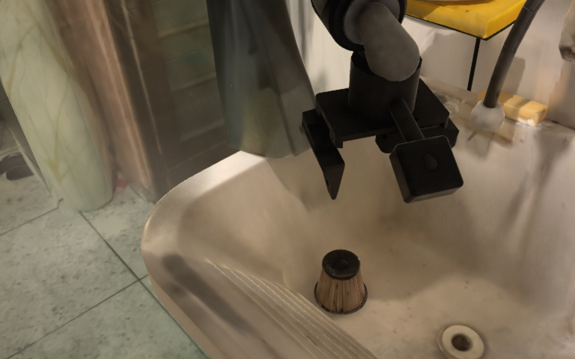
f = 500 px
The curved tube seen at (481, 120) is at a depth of 42.1 cm.
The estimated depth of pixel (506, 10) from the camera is 44.1 cm.
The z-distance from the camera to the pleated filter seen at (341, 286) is 62.5 cm.
